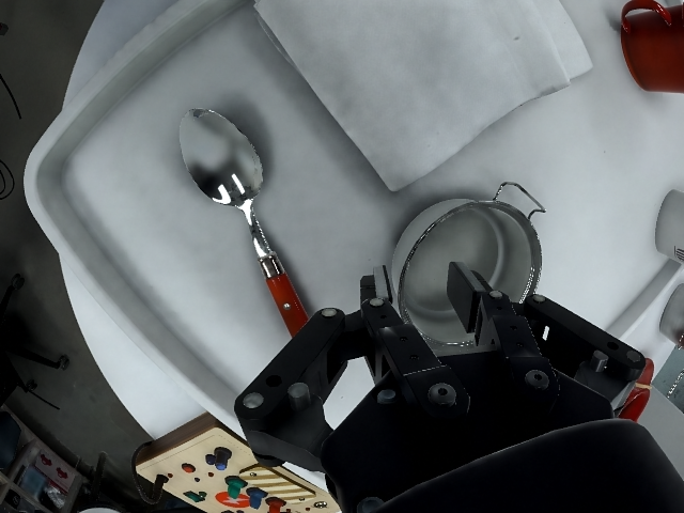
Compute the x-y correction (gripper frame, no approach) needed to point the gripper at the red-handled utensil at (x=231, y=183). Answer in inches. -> 4.1in to the left and 1.9in up
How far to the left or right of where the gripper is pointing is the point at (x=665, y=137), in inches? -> 12.1in to the right
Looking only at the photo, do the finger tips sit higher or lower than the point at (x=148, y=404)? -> higher
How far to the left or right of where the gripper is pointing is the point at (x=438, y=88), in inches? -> 0.5in to the right
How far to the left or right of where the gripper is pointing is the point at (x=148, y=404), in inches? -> 8.5in to the left
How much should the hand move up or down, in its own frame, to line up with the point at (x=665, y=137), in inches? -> 4.7in up
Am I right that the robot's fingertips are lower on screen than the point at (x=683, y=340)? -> no
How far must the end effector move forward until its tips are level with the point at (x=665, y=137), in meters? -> 0.090m
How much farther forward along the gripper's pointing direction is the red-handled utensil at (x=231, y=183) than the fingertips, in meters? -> 0.025m
